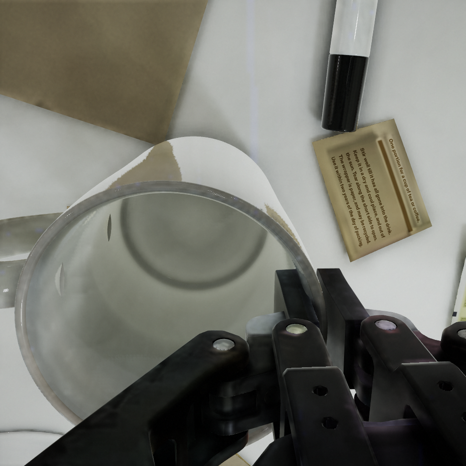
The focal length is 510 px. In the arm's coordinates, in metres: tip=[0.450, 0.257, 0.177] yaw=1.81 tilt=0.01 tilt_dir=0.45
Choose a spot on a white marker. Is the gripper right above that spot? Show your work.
White marker: pixel (361, 21)
Going straight down, the gripper lands at: (270, 211)
Gap right in the image ≈ 0.039 m
Gap up in the image ≈ 0.090 m
Image right, in the arm's axes = (cos(yaw), sin(yaw)) = (cos(1.81), sin(1.81)) = (-0.237, 0.972)
Image up, in the arm's axes = (-sin(yaw), cos(yaw)) = (-0.972, -0.237)
Move = gap right × image right + gap up × image up = 0.039 × (-0.237, 0.972) + 0.090 × (-0.972, -0.237) = (-0.097, 0.017) m
Target = tip + move = (0.450, 0.257) + (-0.097, 0.017) = (0.353, 0.274) m
Length of the move = √((-0.097)² + 0.017²) = 0.098 m
Lined up (within 0.02 m)? 0.098 ≥ 0.02, so no
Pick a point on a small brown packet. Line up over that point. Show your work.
Small brown packet: pixel (370, 197)
Going straight down, the gripper lands at: (270, 211)
Gap right in the image ≈ 0.056 m
Gap up in the image ≈ 0.004 m
Image right, in the arm's axes = (cos(yaw), sin(yaw)) = (cos(1.81), sin(1.81)) = (-0.237, 0.972)
Image up, in the arm's axes = (-sin(yaw), cos(yaw)) = (-0.972, -0.237)
Move = gap right × image right + gap up × image up = 0.056 × (-0.237, 0.972) + 0.004 × (-0.972, -0.237) = (-0.017, 0.053) m
Target = tip + move = (0.450, 0.257) + (-0.017, 0.053) = (0.433, 0.310) m
Length of the move = √((-0.017)² + 0.053²) = 0.056 m
Lined up before the move (within 0.02 m)? 0.056 ≥ 0.02, so no
